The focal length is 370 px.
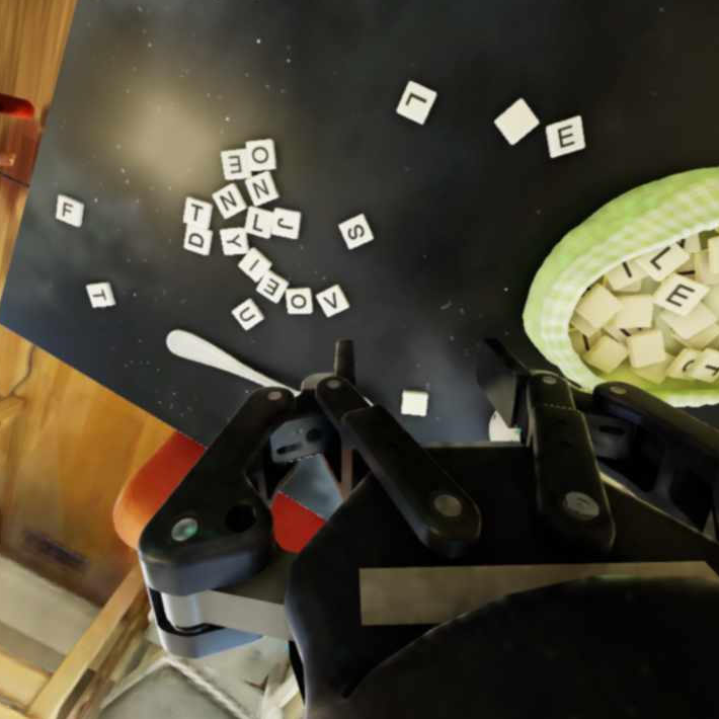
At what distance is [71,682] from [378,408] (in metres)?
1.400

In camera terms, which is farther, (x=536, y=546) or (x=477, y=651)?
(x=536, y=546)

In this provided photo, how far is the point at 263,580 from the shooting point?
0.076 meters

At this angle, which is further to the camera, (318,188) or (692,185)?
(318,188)

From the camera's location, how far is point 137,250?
0.895 feet

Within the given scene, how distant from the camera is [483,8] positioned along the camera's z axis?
185 mm

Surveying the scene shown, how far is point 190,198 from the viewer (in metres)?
0.247

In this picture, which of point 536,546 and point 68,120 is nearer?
point 536,546

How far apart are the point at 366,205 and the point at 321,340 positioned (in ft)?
0.349

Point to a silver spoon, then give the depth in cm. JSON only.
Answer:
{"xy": [195, 348], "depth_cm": 30.0}

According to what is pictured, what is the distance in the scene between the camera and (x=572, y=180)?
220 mm

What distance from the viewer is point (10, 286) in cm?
30.0

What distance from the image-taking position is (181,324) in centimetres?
29.5

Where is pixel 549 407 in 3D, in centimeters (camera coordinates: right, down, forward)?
(5.0, 1.1, 10.4)

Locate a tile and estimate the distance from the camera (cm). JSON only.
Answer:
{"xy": [637, 310], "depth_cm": 21.3}

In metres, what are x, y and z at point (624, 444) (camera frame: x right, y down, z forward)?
(0.080, 0.023, 0.121)

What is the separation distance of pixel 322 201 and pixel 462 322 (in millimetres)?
131

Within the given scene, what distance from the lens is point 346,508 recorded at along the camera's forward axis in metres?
0.083

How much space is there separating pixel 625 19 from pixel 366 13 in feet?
0.475
